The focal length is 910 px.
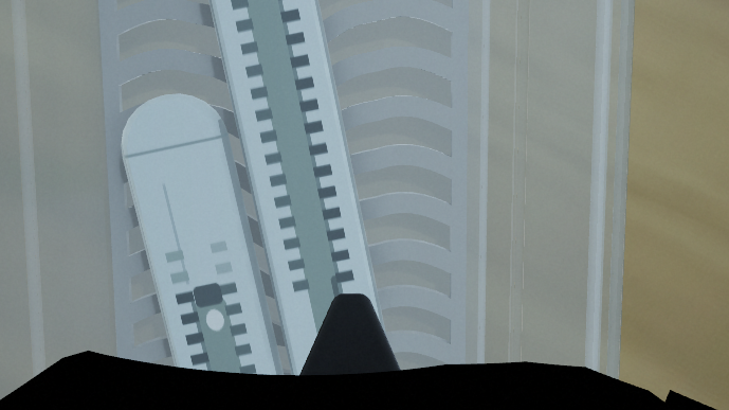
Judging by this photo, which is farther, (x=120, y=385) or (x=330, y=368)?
(x=330, y=368)

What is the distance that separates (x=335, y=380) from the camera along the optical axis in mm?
18

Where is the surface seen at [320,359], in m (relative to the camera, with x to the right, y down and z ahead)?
(-0.005, 0.019, 0.110)

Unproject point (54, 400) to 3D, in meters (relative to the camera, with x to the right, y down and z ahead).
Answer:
(-0.006, 0.004, 0.018)

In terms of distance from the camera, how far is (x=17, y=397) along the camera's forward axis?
0.017 m

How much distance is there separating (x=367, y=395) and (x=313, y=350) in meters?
0.096

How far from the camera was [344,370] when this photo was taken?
0.353 ft

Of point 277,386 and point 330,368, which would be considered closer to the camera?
point 277,386

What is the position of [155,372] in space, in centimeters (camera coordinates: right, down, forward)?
(-0.4, 0.3, 1.7)

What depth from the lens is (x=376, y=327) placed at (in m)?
0.118

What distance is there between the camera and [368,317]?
12.1 centimetres

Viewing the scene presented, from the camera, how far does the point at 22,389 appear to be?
0.66 inches

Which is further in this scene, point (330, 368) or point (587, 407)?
point (330, 368)

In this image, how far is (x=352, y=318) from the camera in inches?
4.75

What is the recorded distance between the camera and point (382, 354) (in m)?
0.111

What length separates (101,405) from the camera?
1.8cm

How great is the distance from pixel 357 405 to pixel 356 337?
9.8 centimetres
